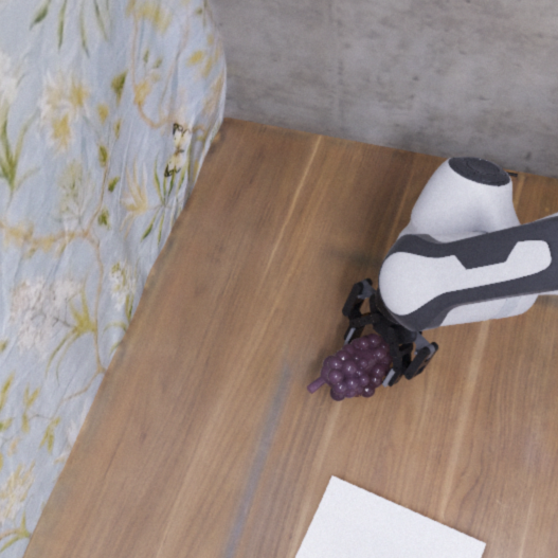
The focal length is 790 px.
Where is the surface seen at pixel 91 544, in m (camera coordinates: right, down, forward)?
(-0.256, 0.362, 1.055)

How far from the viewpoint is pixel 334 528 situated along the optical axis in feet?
3.392

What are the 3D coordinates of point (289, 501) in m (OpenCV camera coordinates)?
(0.014, 0.303, 1.061)

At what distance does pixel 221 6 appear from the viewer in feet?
4.063

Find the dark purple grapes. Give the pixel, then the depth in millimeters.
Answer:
[363,363], 1043 millimeters

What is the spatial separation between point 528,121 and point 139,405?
2.379ft

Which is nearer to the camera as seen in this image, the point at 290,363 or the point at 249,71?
the point at 290,363

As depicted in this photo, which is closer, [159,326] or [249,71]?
[159,326]

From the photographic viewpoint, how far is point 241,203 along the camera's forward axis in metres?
1.325

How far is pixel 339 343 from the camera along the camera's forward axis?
1.176 m

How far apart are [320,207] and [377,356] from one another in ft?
1.108

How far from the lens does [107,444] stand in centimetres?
112.8

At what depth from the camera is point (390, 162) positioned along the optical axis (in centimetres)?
134.0

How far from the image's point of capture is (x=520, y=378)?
44.19 inches

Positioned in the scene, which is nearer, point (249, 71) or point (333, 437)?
point (333, 437)

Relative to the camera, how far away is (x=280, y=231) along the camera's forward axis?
1289 mm

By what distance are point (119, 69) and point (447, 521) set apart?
2.406ft

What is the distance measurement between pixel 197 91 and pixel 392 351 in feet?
1.680
